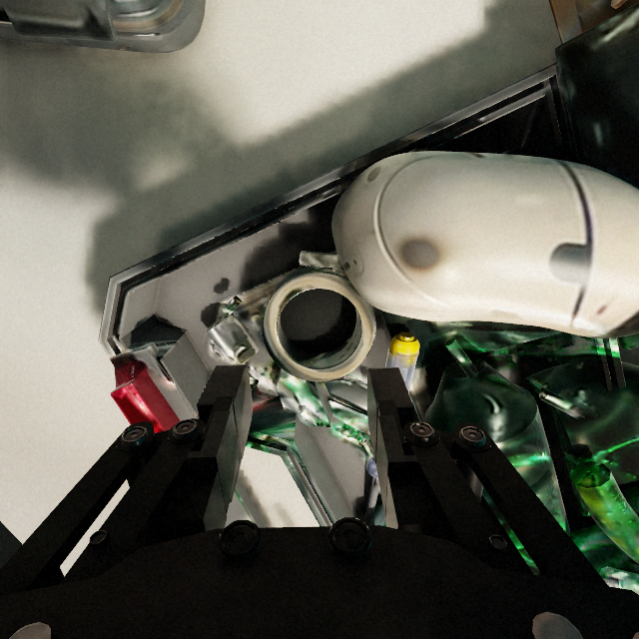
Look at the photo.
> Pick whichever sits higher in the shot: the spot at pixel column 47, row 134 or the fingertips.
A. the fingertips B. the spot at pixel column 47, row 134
B.
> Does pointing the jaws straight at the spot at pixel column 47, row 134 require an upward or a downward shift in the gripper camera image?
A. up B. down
A.
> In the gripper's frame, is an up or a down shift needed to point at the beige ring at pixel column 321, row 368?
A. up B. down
B.
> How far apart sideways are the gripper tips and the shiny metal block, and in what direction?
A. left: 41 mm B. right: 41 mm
A.
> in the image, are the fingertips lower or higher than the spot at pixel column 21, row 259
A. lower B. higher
A.
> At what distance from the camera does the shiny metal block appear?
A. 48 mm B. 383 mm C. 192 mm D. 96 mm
C.
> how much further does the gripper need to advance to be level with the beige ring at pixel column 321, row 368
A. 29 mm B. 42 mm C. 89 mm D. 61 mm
D.
